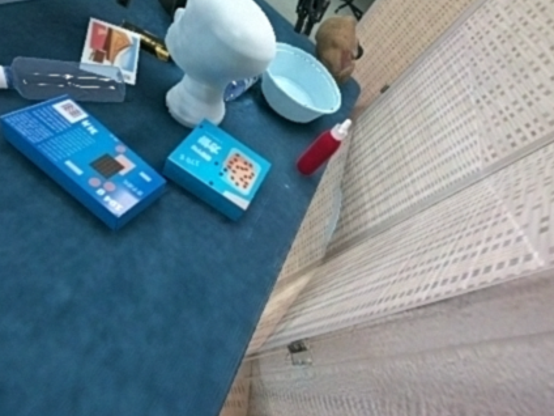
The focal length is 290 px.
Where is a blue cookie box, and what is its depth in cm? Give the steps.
Location: (86, 155)
Opposite edges: (57, 181), (105, 127)
Apparent size = sqrt((105 - 57)^2 + (181 - 127)^2) = 72 px
True size: about 11.0 cm
Distance from the camera = focal length * true size / apparent size = 290 * 11.0 / 72 = 44.3 cm
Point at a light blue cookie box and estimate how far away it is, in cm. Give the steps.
Location: (234, 172)
Opposite edges: (180, 144), (254, 193)
Apparent size = sqrt((254 - 180)^2 + (193 - 144)^2) = 89 px
True size: about 16.3 cm
Distance from the camera = focal length * true size / apparent size = 290 * 16.3 / 89 = 53.1 cm
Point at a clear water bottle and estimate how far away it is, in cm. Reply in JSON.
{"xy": [21, 76], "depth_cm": 44.1}
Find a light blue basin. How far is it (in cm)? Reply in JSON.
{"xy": [295, 79], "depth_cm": 91.2}
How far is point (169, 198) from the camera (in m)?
0.521
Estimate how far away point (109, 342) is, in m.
0.380
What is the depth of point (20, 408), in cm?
31.4
